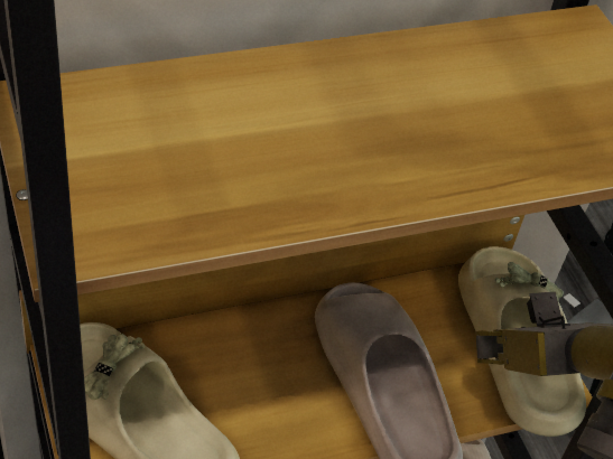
Is the surface at [11, 342] more remote from the camera than the surface at [356, 78]? True or false?
=> True.
Is the grey slipper @ [419, 425] more remote from the camera than the surface at [93, 123]? True or false?
=> True.
Is the surface at [109, 378] more remote from the camera than the surface at [285, 169]? True or false?
=> True.
Now find how far the surface at [93, 123] is from the grey slipper @ [419, 425].
=> That's roughly 48.5 cm.
Tell me how far into the scene the surface at [299, 16] sits, measured from the camera.
=> Somewhere near 110.9 cm.
What is the direct line distance between the surface at [109, 378] and the surface at [356, 78]?
=> About 39.1 cm.
Guess how far the surface at [49, 403] is from the lens.
=> About 100.3 cm from the camera.
